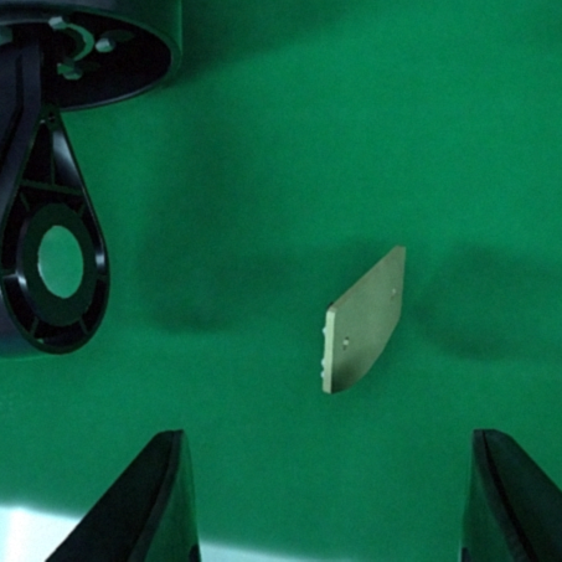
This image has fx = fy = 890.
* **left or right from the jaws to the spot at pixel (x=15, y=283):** left
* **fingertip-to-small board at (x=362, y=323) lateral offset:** right 7 mm
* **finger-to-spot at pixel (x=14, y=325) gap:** 61 mm
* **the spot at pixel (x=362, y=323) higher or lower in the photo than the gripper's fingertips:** higher
